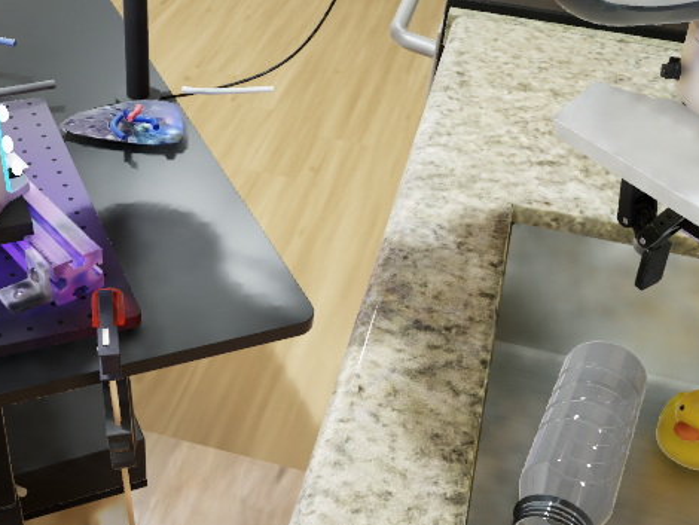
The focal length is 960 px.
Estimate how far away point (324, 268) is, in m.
2.11
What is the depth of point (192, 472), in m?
1.64
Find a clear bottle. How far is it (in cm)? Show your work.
Position in the image: (568, 464)
Opposite edges: (534, 441), (624, 467)
Size in pixels = sqrt((624 - 534)**2 + (467 - 441)**2) = 94 px
Actual size ~ 6.7 cm
Depth = focal length * actual size / size in pixels = 960 * 6.7 / 94 = 68.4 cm
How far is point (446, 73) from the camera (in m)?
0.97
